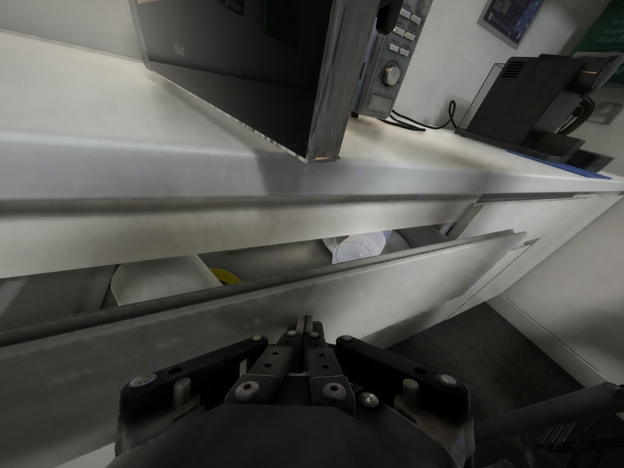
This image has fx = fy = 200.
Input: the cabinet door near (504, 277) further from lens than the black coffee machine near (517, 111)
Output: Yep
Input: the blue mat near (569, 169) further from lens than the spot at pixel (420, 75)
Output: Nope
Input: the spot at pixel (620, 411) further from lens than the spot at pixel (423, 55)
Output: Nope
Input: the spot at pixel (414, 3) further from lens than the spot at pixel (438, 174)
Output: Yep
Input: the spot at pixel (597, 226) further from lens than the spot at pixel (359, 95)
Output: Yep
